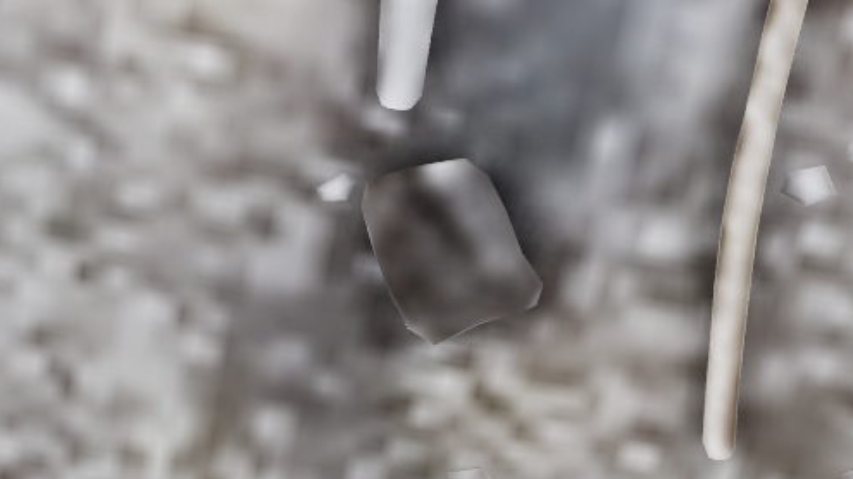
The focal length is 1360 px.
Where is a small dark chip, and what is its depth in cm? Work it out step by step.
Pixel: (443, 262)
Opposite edges: (417, 165), (479, 323)
Size in pixels = sqrt((479 - 417)**2 + (323 - 165)**2) = 170 px
Real size ~ 1.7 cm
Distance from the camera = focal length * real size / size in pixels = 1360 * 1.7 / 170 = 13.6 cm
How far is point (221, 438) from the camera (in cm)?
14.7
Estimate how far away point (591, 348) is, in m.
0.145
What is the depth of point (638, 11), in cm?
13.5
